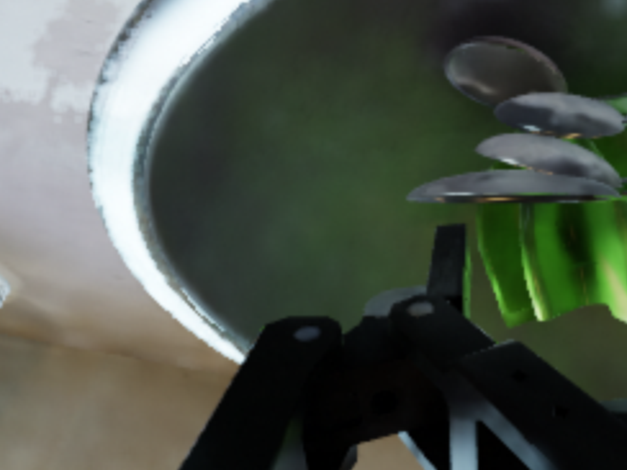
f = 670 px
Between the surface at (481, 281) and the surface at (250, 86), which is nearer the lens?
the surface at (250, 86)
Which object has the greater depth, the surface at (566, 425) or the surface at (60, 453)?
the surface at (60, 453)
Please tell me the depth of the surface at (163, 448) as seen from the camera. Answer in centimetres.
around 45.5 cm
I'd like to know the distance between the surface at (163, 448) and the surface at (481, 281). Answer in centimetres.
around 31.2 cm
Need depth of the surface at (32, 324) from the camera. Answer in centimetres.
around 46.9 cm
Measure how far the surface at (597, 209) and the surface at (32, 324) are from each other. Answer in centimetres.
around 39.9 cm
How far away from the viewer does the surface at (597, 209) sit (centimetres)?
around 14.5 cm
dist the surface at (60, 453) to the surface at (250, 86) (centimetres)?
around 38.8 cm
